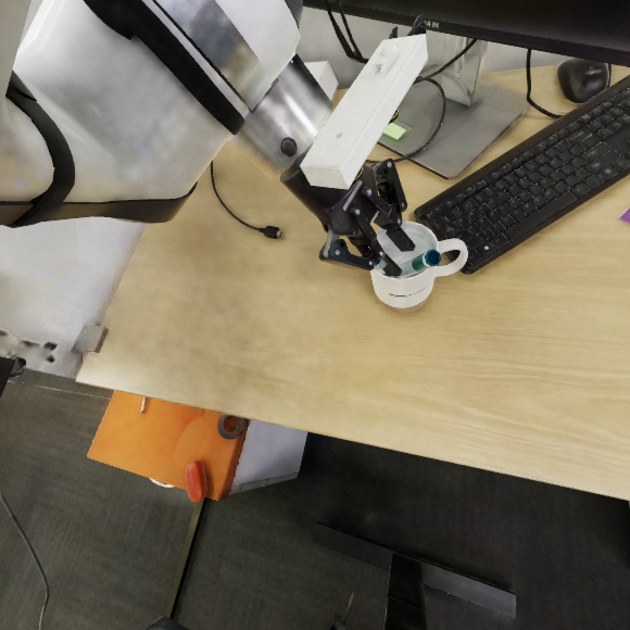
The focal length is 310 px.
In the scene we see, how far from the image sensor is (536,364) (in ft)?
1.306

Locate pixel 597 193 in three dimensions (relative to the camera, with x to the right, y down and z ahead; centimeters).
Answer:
(42.1, -17.8, 45.5)

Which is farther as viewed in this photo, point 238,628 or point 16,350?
point 238,628

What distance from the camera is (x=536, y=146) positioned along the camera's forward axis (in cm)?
50.3

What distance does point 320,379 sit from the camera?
0.469 meters

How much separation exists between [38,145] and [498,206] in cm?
54.4

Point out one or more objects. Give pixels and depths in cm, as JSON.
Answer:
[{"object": "black cable", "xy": [436, 83], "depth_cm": 57.0}, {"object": "tape roll", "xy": [227, 433], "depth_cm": 68.4}, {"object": "reddish rounded capsule", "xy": [194, 476], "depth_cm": 66.4}, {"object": "black keyboard", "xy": [622, 137], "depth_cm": 47.1}]

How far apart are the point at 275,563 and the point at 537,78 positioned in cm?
149.5

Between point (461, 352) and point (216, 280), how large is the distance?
1.454 ft

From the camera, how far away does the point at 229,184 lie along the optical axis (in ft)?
2.295

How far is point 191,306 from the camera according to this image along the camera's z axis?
59.2 cm

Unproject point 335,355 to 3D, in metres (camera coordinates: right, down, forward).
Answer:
(0.032, 0.065, 0.478)

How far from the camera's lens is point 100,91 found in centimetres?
15.2

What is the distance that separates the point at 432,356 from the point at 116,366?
554 millimetres

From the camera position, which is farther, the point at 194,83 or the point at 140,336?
the point at 140,336

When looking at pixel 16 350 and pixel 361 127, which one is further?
pixel 16 350

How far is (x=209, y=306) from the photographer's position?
58.1 cm

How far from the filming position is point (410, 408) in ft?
1.372
